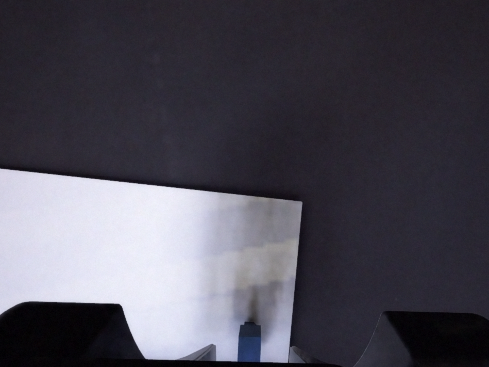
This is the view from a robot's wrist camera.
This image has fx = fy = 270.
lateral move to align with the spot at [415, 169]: 112 millimeters right
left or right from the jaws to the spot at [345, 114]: Right
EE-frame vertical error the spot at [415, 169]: 80 millimeters up
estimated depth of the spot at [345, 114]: 193 millimeters
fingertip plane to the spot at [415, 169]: 75 millimeters
